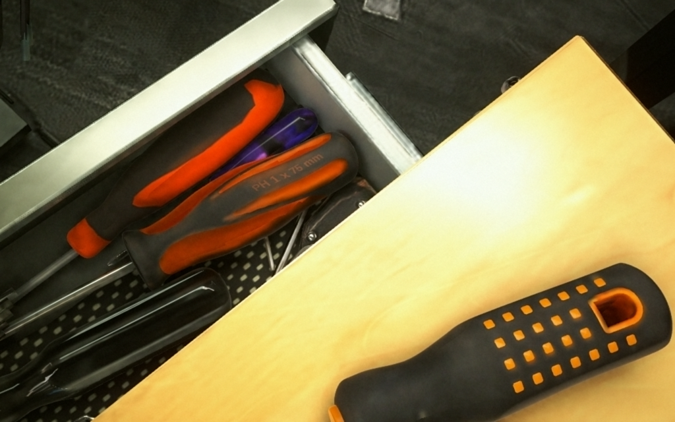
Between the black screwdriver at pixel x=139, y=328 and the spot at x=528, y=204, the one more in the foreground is the spot at x=528, y=204.
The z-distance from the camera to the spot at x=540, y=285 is twenty-four centimetres.
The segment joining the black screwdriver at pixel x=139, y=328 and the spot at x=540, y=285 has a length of sixteen centimetres.
